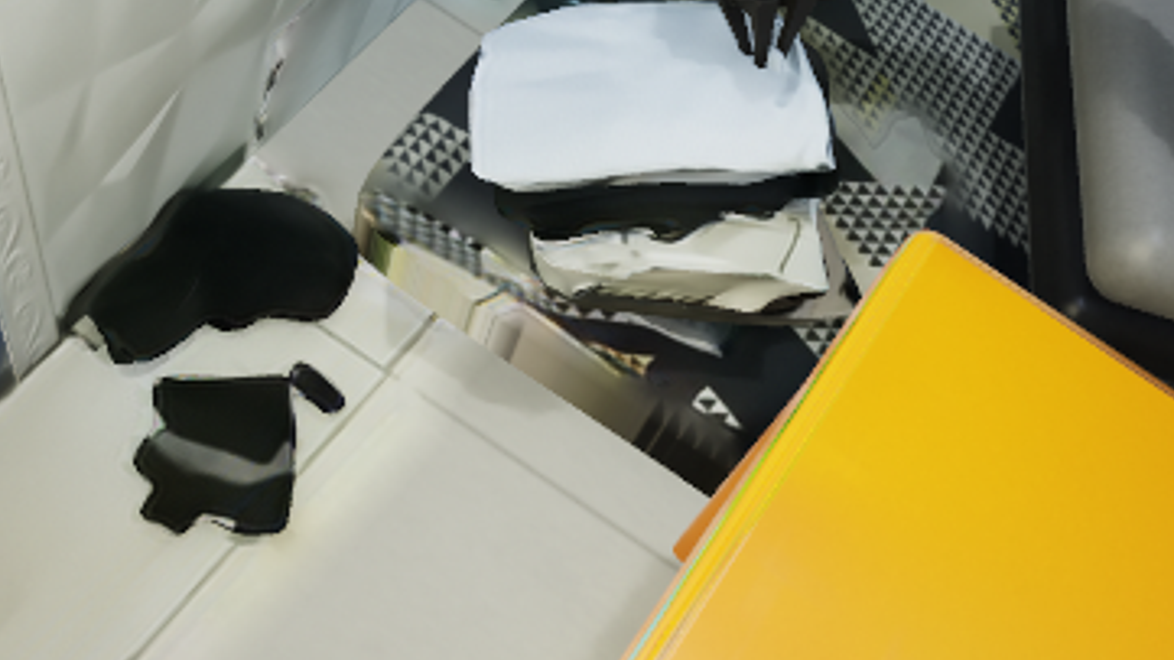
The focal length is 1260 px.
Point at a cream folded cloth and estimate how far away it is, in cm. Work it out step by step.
Location: (778, 264)
Edge pixels: (546, 285), (822, 249)
Span in the image = √((822 − 546)² + (285 − 249)²) = 278 px
Physical span ≈ 22.0 cm
Distance from the camera = focal length × physical span / span in the image = 1260 × 22.0 / 278 = 99.7 cm
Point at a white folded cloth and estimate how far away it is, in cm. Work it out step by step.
Location: (655, 63)
Edge pixels: (468, 100), (822, 89)
Span in the image = √((822 − 468)² + (100 − 89)²) = 354 px
Physical span ≈ 27.0 cm
Distance from the camera = focal length × physical span / span in the image = 1260 × 27.0 / 354 = 96.1 cm
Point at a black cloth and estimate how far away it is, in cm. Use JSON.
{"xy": [619, 212], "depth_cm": 96.3}
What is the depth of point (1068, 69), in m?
1.245
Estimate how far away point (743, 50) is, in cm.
98.0
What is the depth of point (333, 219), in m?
1.158
